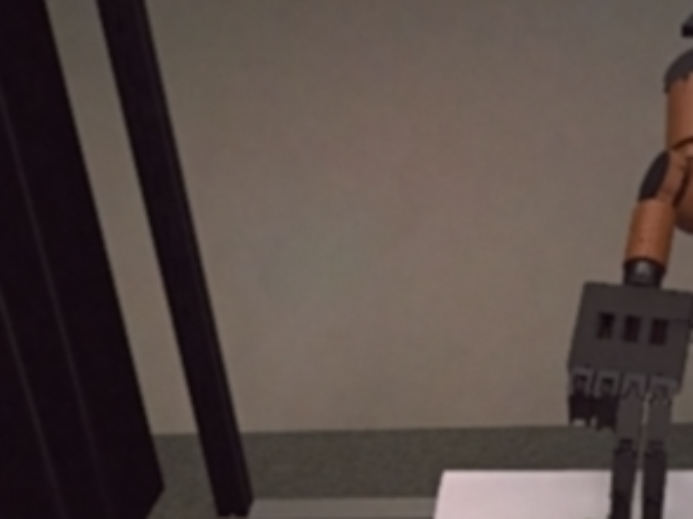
Operator: For the point at x=186, y=360 and the point at x=621, y=383, which is farther from the camera?
Robot: Between the point at x=621, y=383 and the point at x=186, y=360, the one that lies farther from the camera is the point at x=186, y=360.
Operator: For the point at x=482, y=315 and the point at x=45, y=182, which is farther from the camera?
Robot: Between the point at x=45, y=182 and the point at x=482, y=315, the one that lies farther from the camera is the point at x=482, y=315.
Operator: If I'm looking through this camera, how far away is the point at x=85, y=344? Use meters.
Robot: Relative to the camera, the point at x=85, y=344 sits at a depth of 2.56 m.
